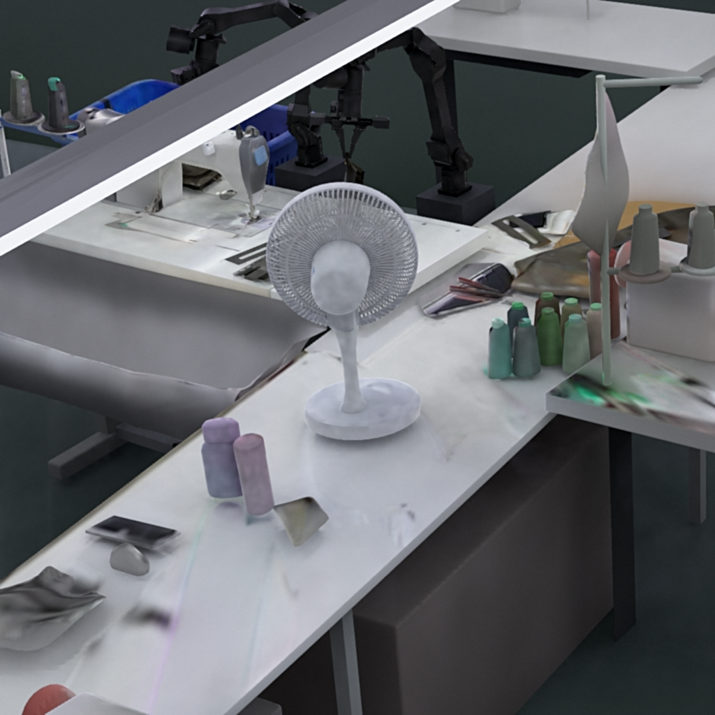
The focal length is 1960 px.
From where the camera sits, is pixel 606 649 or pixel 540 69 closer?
pixel 606 649

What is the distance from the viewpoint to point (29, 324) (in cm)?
490.5

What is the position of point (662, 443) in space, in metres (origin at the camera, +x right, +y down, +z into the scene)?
(0.792, 0.224, 5.103)

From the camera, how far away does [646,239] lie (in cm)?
368.8

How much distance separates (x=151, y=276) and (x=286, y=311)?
0.418 m

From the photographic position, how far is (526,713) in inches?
163.43

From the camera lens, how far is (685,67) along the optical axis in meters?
5.498

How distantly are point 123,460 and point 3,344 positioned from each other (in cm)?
92.7

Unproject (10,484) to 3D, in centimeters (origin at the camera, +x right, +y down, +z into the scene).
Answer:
(-92.7, 34.0, 523.9)

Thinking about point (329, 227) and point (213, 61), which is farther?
point (213, 61)

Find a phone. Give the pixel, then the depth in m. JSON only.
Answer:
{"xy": [133, 533], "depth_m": 3.620}

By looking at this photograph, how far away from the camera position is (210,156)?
4.734 m

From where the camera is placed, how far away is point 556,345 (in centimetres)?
406.7

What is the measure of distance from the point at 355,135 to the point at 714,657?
1.413m

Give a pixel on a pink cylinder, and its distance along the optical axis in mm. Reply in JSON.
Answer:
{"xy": [255, 505], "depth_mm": 3648}

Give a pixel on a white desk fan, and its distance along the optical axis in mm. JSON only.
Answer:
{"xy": [348, 253], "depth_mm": 3691}

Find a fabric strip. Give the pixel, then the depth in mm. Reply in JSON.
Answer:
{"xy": [518, 231], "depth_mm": 4693}

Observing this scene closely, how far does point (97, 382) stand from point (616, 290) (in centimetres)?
113.9

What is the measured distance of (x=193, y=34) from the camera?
497.3cm

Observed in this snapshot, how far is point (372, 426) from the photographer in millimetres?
3830

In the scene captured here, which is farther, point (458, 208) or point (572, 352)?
point (458, 208)
